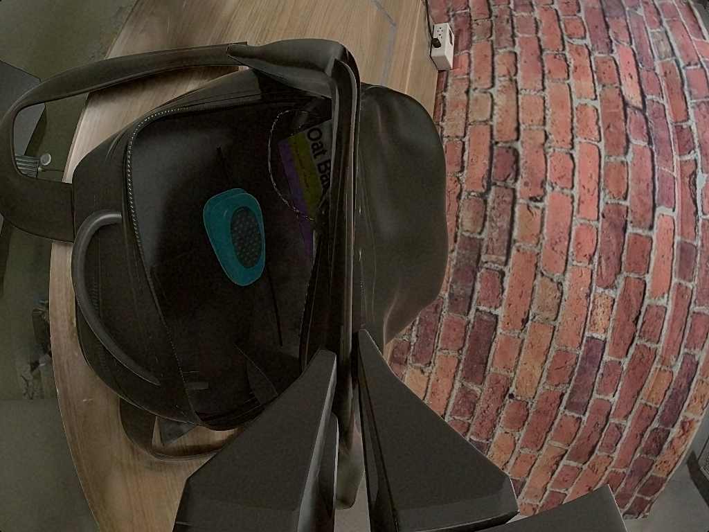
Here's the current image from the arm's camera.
From the camera's viewpoint, the farther of the white power strip box at (445, 54) and the spot at (449, 479) is the white power strip box at (445, 54).
Measured from the camera, the closer of the spot at (153, 159) and the spot at (210, 151) is the spot at (153, 159).
From where the picture was taken, the spot at (559, 328) is about 566 millimetres away.
Ranking the spot at (627, 313) and the spot at (135, 68) by depth, the farther comes out as the spot at (627, 313).
The spot at (225, 63) appears at a camera distance of 244 millimetres.
